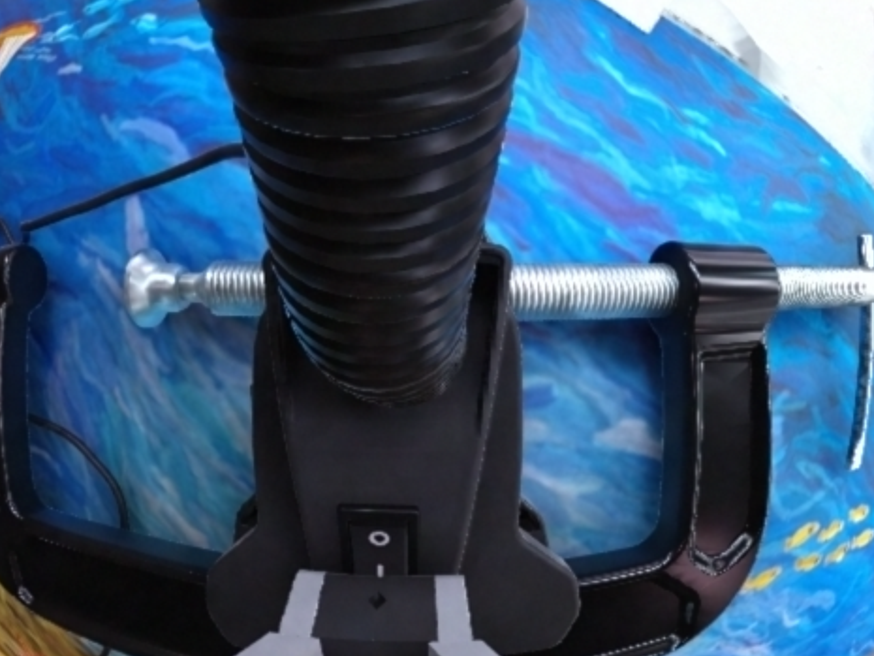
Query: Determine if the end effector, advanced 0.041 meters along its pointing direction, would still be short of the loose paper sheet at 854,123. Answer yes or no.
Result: Yes.
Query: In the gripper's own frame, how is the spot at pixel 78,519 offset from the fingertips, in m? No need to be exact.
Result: left by 0.11; down by 0.03; forward by 0.03
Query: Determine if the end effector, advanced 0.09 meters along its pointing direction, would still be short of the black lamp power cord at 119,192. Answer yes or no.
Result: No.
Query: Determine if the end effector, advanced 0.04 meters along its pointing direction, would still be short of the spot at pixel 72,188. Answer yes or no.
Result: Yes.
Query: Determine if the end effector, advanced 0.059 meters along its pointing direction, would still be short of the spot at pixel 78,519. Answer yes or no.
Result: No.
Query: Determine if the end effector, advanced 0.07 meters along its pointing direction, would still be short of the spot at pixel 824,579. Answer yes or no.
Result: No.
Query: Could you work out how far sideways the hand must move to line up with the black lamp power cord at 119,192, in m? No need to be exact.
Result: left by 0.08
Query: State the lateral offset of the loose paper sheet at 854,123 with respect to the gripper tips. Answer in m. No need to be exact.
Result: right by 0.24
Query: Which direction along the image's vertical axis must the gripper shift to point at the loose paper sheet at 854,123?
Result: up
